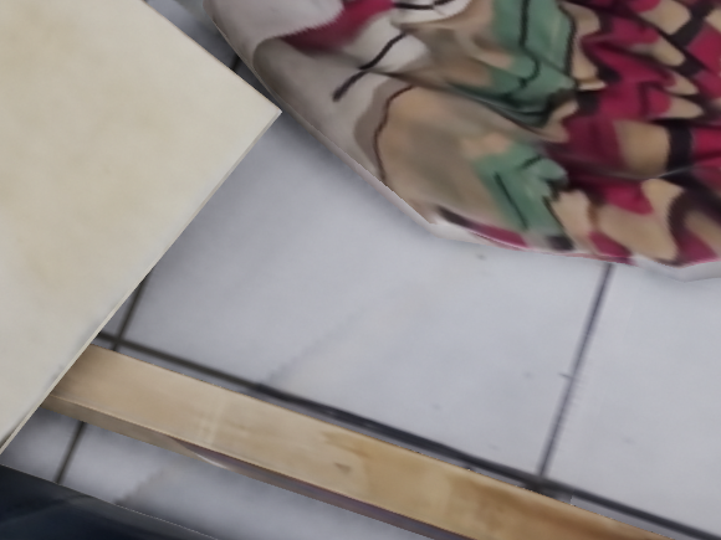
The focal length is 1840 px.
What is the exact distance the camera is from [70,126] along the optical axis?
76.0 centimetres

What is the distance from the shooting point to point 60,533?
766 mm

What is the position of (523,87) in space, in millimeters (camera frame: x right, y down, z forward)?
(75, -84, 846)

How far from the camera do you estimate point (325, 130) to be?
0.82 meters

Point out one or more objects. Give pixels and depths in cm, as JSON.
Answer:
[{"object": "light wooden strip", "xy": [277, 441], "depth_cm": 76.5}]

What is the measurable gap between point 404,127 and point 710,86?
0.14 metres

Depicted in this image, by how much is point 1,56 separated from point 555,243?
253 mm

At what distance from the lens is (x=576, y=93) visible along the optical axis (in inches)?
33.06

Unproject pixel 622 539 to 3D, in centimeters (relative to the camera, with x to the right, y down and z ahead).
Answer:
(10.6, 10.9, 74.6)

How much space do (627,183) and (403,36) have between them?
0.12 meters

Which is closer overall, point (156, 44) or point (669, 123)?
point (156, 44)

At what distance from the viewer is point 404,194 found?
0.81 m

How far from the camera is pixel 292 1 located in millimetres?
838

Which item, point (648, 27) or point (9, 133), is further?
point (648, 27)

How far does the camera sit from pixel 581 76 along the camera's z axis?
0.84m

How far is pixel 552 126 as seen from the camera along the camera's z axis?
0.83 m

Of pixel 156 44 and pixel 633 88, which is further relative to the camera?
pixel 633 88

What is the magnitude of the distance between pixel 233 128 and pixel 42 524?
0.599ft
